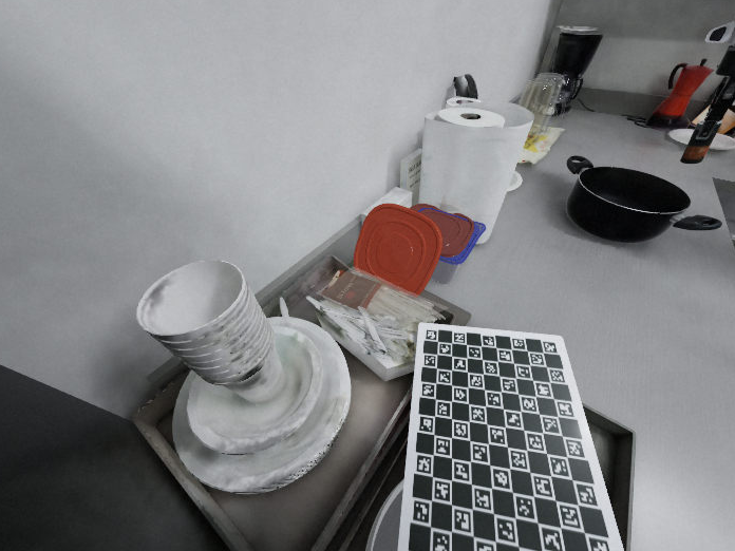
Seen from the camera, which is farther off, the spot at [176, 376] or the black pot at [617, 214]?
the black pot at [617, 214]
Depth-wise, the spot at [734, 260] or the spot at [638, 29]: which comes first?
the spot at [734, 260]
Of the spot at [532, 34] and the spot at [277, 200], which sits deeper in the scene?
the spot at [532, 34]
